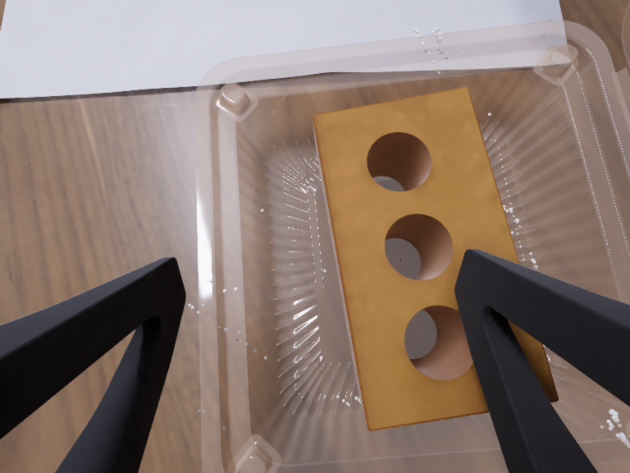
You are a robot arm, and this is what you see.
In this image, the depth of the brown block at pixel (362,215) is roughly 10.6 cm.
Point (36,463) appears at a camera distance of 13.4 cm.
The range from the camera to point (1,6) is 18.1 cm.
In this image, the depth of point (403,178) is roughly 14.1 cm.
